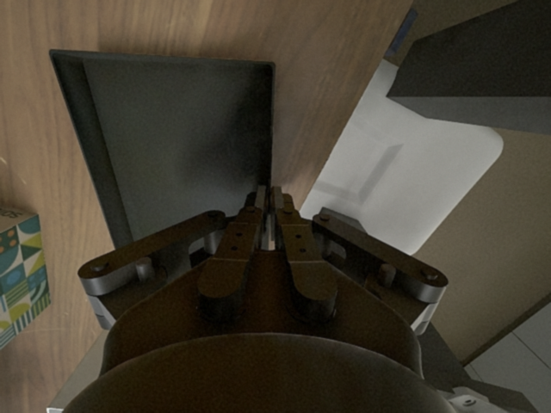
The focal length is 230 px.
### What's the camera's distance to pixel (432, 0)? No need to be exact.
It's roughly 82 centimeters from the lens.

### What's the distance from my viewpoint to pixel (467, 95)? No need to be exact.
About 36 centimeters from the camera.

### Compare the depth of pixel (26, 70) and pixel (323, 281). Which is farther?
Pixel (26, 70), it's more distant.

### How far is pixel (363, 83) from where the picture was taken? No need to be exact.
Pixel (363, 83) sits about 15 centimeters away.

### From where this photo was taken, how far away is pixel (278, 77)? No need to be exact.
Maybe 15 centimeters.

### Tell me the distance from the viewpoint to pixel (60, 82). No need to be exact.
Close to 12 centimeters.

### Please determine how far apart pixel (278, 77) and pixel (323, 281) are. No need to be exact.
I'd say 14 centimeters.

